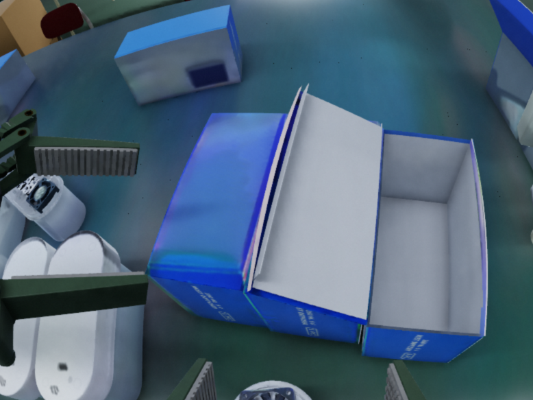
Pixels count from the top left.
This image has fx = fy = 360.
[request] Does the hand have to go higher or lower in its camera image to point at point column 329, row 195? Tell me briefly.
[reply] The gripper should go up.
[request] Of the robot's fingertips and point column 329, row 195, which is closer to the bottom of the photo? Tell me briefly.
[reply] The robot's fingertips are nearer the bottom of the photo than point column 329, row 195.
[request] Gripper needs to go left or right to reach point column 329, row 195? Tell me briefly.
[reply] Hmm, right.
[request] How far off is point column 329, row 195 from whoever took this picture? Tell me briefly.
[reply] I'd say 24.9 centimeters.
